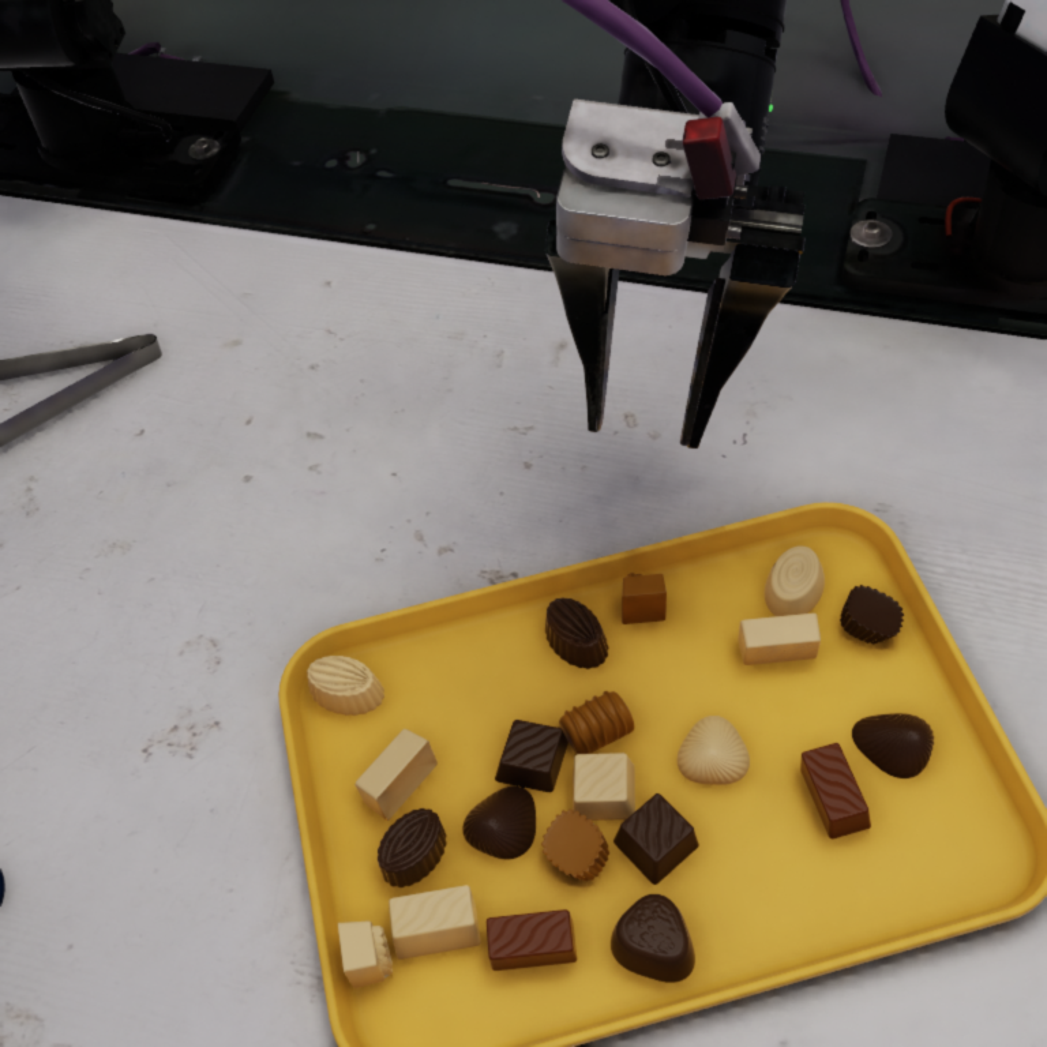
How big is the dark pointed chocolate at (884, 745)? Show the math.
Physical size ~ 3.3 cm
Endpoints: (856, 745), (933, 745)
Apparent size = 933 - 856 = 77 px
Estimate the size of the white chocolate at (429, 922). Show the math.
Physical size ~ 3.6 cm
Endpoints: (391, 929), (477, 914)
Apparent size = sqrt((477 - 391)**2 + (929 - 914)**2) = 87 px
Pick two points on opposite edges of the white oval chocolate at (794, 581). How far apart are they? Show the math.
Physical size ~ 2.9 cm
Endpoints: (766, 581), (824, 581)
Apparent size = 824 - 766 = 58 px
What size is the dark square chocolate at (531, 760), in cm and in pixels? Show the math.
Physical size ~ 2.9 cm
Endpoints: (523, 787), (542, 724)
Apparent size = sqrt((542 - 523)**2 + (787 - 724)**2) = 66 px
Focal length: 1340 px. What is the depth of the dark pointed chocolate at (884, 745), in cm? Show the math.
Distance from the camera = focal length * physical size / apparent size = 1340 * 3.3 / 77 = 57.4 cm
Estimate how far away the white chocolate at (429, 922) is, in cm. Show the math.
Distance from the camera = focal length * physical size / apparent size = 1340 * 3.6 / 87 = 55.4 cm
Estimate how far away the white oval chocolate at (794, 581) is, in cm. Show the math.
Distance from the camera = focal length * physical size / apparent size = 1340 * 2.9 / 58 = 67.0 cm
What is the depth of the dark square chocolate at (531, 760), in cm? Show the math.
Distance from the camera = focal length * physical size / apparent size = 1340 * 2.9 / 66 = 58.9 cm
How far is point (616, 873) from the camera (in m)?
0.57
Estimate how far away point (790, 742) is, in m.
0.61
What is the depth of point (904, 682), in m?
0.62
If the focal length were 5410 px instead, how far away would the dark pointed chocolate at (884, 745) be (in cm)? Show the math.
Distance from the camera = focal length * physical size / apparent size = 5410 * 3.3 / 77 = 231.9 cm
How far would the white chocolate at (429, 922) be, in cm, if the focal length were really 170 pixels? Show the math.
Distance from the camera = focal length * physical size / apparent size = 170 * 3.6 / 87 = 7.0 cm
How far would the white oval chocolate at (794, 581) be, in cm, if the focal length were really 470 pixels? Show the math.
Distance from the camera = focal length * physical size / apparent size = 470 * 2.9 / 58 = 23.5 cm
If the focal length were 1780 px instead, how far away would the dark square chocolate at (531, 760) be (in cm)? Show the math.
Distance from the camera = focal length * physical size / apparent size = 1780 * 2.9 / 66 = 78.2 cm
